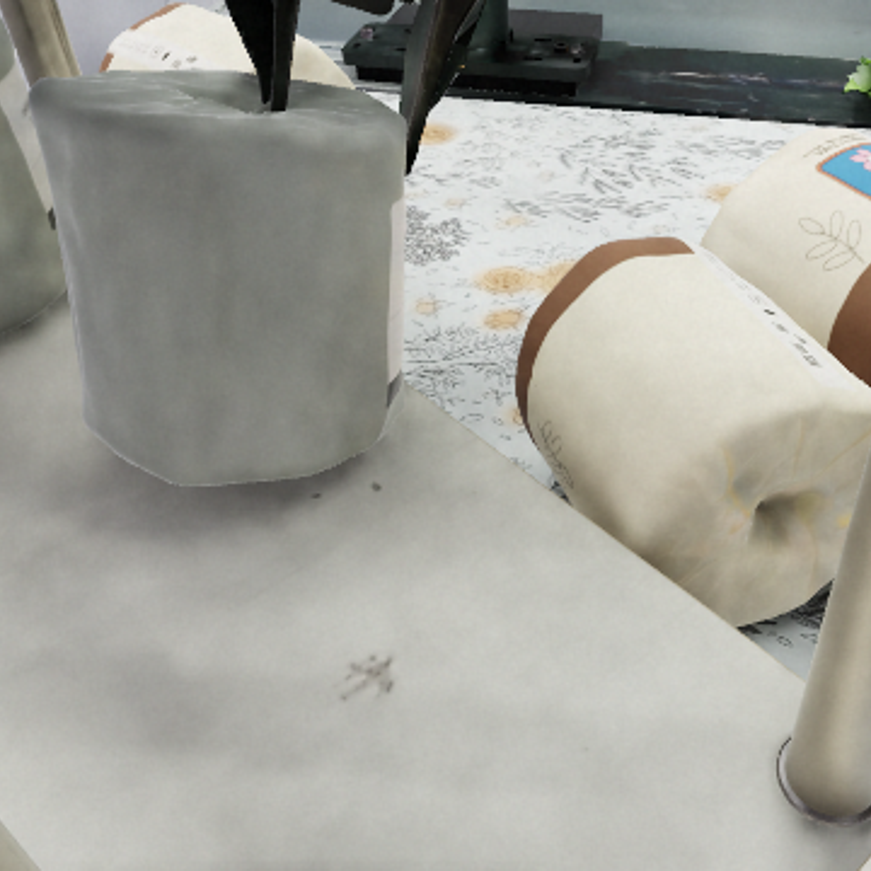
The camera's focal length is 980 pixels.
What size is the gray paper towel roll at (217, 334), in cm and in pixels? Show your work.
Physical size: about 13.7 cm
Endpoints: (217, 70), (217, 486)
Size in pixels = 486 - 70 = 416 px
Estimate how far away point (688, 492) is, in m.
0.311
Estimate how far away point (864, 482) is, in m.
0.189
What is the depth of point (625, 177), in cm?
65.9
